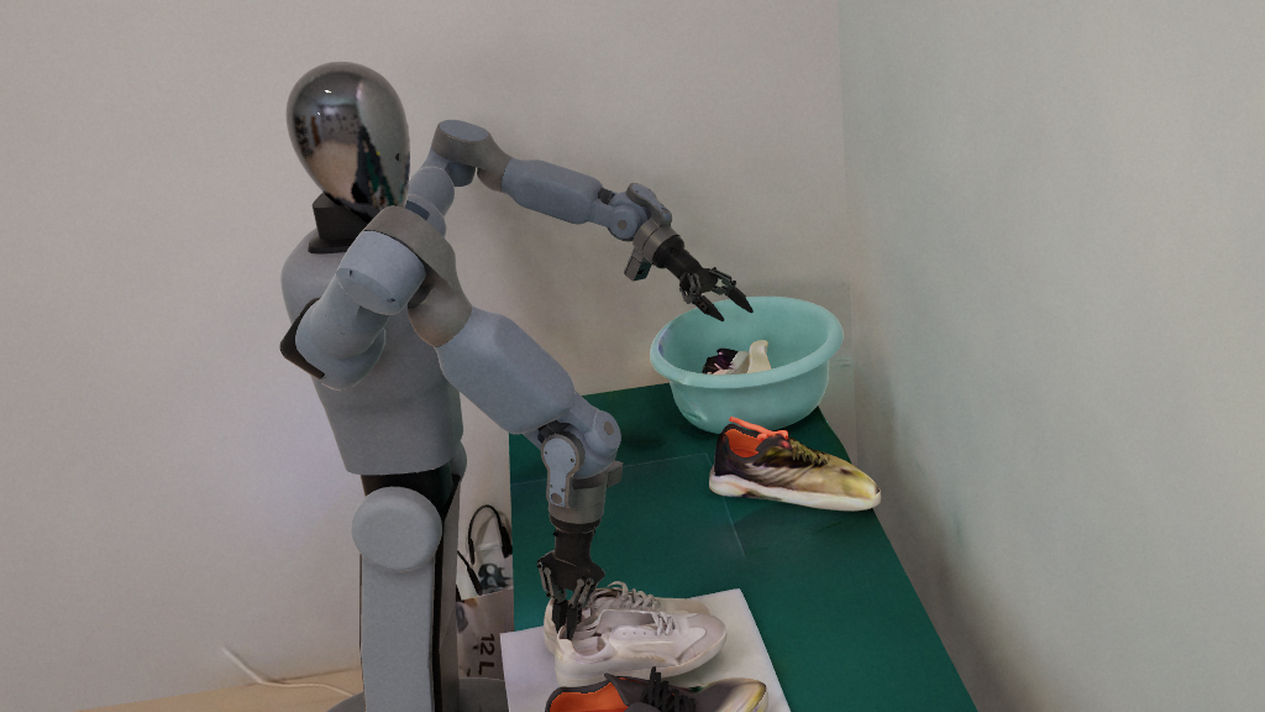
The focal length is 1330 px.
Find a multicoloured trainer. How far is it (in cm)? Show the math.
Pixel: (790, 472)
Edge pixels: (715, 453), (879, 488)
Span in pixels = sqrt((879 - 715)^2 + (488 - 453)^2) = 168 px
Physical span: about 28.5 cm
Depth = focal length * physical span / span in pixels = 1330 * 28.5 / 168 = 225.6 cm
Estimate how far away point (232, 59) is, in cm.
255.2
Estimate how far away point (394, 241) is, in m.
1.53
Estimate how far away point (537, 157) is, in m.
2.69
